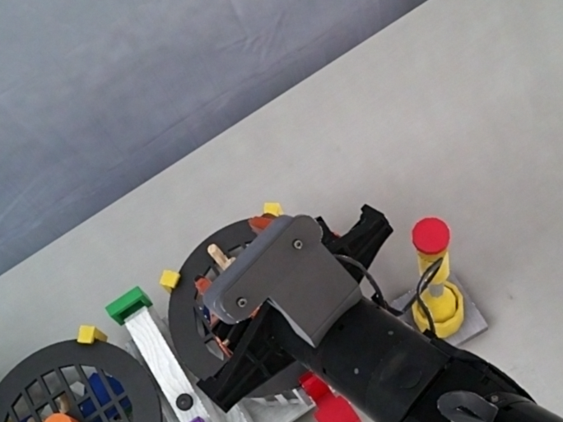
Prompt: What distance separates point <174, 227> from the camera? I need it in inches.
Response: 32.8

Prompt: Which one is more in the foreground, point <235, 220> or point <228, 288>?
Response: point <228, 288>

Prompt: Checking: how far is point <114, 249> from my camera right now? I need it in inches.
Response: 32.9

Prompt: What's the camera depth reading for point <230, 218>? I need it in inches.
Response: 32.5

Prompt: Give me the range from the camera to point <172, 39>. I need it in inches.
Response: 32.7

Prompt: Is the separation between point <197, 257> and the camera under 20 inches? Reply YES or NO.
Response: NO

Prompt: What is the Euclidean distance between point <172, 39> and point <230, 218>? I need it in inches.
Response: 7.3

